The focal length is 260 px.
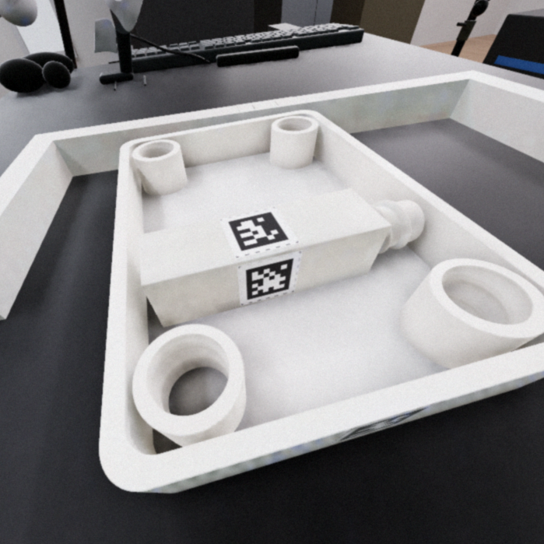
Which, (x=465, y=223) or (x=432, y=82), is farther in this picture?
(x=432, y=82)

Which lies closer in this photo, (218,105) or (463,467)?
(463,467)

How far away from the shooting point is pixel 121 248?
10.2cm

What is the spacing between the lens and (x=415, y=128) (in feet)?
0.903

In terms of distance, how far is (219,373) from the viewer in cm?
9.5

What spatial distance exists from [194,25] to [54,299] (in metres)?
1.325

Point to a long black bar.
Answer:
(293, 50)

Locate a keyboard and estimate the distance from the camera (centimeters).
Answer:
(184, 50), 47.5 centimeters

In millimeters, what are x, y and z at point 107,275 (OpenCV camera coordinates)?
(-96, 3, 131)

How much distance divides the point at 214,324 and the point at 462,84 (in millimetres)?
304

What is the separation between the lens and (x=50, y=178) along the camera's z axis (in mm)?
169

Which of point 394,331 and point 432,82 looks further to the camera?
point 432,82

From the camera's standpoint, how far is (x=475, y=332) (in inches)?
3.54

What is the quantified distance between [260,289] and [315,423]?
58mm

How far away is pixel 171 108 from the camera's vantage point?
12.60 inches

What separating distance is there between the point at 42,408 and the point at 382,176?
7.69 inches

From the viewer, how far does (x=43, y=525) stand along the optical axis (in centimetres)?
6.2

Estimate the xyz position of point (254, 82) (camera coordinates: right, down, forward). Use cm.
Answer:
(-3.7, -26.7, 39.1)

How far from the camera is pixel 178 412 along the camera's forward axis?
0.273 ft
